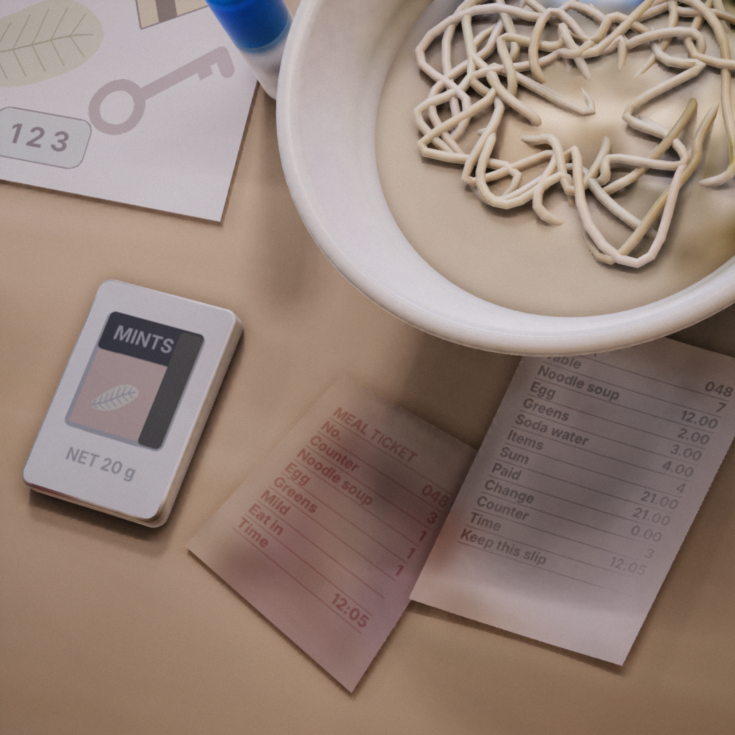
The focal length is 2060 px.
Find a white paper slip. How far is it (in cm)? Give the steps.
Location: (574, 463)
Edges: (484, 437), (687, 532)
Apparent span = √((687 − 484)² + (532 − 437)²) = 224 px
Real span ≈ 8.2 cm
Distance from the camera = focal length × real span ÷ apparent span = 2060 × 8.2 ÷ 224 = 75.4 cm
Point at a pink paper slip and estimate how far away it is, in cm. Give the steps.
Location: (353, 463)
Edges: (268, 619), (437, 427)
Apparent span = √((437 − 268)² + (619 − 427)²) = 256 px
Real span ≈ 9.4 cm
Distance from the camera = focal length × real span ÷ apparent span = 2060 × 9.4 ÷ 256 = 75.6 cm
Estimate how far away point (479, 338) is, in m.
0.664
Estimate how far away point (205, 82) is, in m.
0.845
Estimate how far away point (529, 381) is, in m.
0.757
